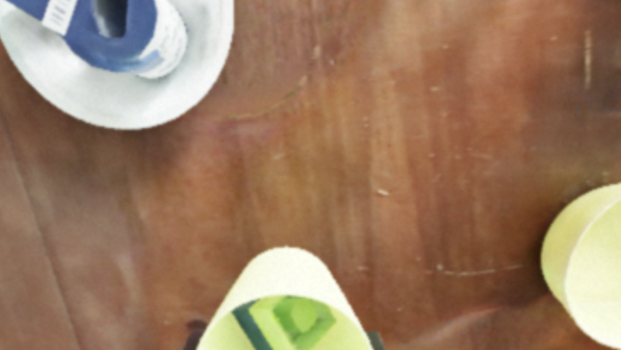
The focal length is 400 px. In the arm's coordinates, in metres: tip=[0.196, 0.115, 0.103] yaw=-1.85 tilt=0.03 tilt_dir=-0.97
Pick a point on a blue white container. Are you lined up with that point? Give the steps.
Blue white container: at (121, 0)
Spot straight below the gripper: (285, 328)
Error right in the image ≈ -0.096 m
Error up in the image ≈ 0.170 m
Image right, in the arm's axes = (cos(yaw), sin(yaw)) = (cos(-1.85), sin(-1.85)) = (-0.276, -0.961)
Image up, in the arm's axes = (-sin(yaw), cos(yaw)) = (0.961, -0.276)
Move = error right * image right + error up * image up = -0.096 * (-0.276, -0.961) + 0.170 * (0.961, -0.276) = (0.190, 0.045) m
New position = tip + move = (0.196, 0.115) + (0.190, 0.045) = (0.386, 0.160) m
Distance to move = sqrt(0.190^2 + 0.045^2) = 0.195 m
Lined up (within 0.02 m)? 0.195 >= 0.02, so no
